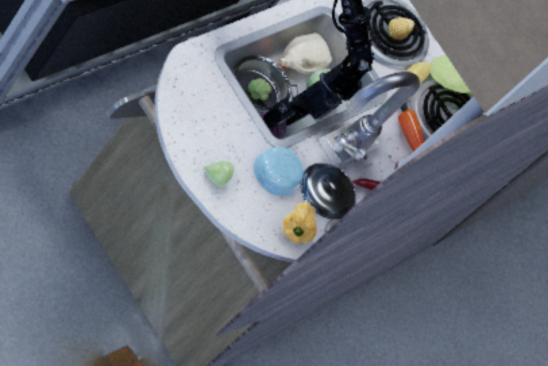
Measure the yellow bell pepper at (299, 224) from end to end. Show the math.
True size ~ 5.8 cm
Endpoints: (299, 202), (299, 241)
Size in the image = 241 - 202 = 39 px
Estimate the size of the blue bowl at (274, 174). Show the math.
True size ~ 7.5 cm
Endpoints: (253, 171), (303, 171)
Size in the image = 303 - 253 = 50 px
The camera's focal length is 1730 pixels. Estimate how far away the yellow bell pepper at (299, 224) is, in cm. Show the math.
Distance = focal length * true size / size in the image = 1730 * 5.8 / 39 = 257.3 cm
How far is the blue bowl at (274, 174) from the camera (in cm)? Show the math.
Distance = focal length * true size / size in the image = 1730 * 7.5 / 50 = 259.5 cm
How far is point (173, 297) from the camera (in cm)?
292.3
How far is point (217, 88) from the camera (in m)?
2.611
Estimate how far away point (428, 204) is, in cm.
272.3
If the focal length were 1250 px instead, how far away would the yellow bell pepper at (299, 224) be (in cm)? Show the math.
Distance = focal length * true size / size in the image = 1250 * 5.8 / 39 = 185.9 cm
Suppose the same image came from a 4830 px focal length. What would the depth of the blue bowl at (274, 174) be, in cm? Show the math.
Distance = focal length * true size / size in the image = 4830 * 7.5 / 50 = 724.5 cm
